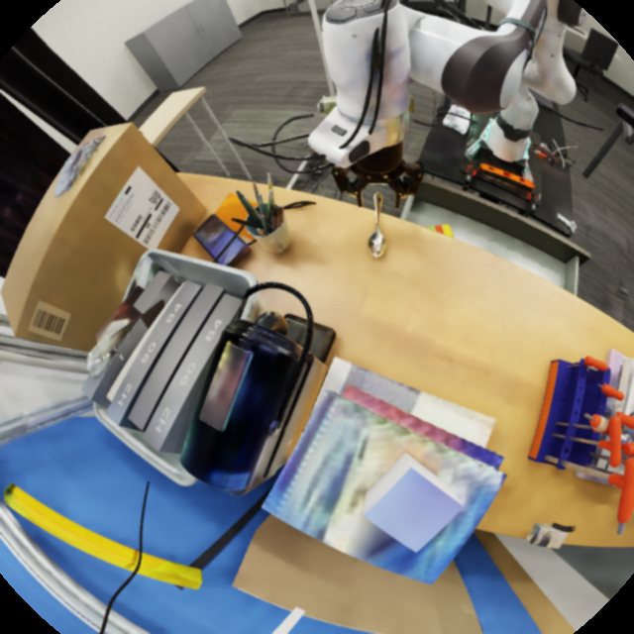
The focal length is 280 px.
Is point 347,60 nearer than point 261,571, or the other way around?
point 347,60

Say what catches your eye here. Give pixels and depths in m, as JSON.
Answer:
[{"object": "pen cup", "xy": [271, 244], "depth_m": 0.510}, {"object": "white box", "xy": [409, 483], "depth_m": 0.209}, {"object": "metal spoon", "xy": [378, 246], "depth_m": 0.518}, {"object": "black machine", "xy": [247, 412], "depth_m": 0.278}, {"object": "book", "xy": [328, 480], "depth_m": 0.276}]

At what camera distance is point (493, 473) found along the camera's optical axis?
24.1 centimetres

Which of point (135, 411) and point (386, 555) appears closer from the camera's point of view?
point (386, 555)

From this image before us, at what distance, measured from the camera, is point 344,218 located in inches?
21.63

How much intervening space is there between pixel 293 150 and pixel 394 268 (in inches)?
70.90

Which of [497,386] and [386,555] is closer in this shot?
[386,555]

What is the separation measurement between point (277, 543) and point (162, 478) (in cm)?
36.8

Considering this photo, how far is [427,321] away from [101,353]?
54.1 centimetres

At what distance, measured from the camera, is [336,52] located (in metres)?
0.18

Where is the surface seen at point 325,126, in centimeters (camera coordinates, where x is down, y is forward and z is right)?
(-22.7, 28.1, 1.0)

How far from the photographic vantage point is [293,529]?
1.932 feet

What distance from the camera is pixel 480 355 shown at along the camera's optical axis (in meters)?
0.44

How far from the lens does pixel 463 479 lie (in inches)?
9.73

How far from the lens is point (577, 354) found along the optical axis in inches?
15.31

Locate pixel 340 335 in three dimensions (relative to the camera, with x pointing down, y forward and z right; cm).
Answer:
(3.2, 49.4, 4.1)

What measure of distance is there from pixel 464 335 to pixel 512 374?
0.403ft

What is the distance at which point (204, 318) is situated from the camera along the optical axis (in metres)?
0.38
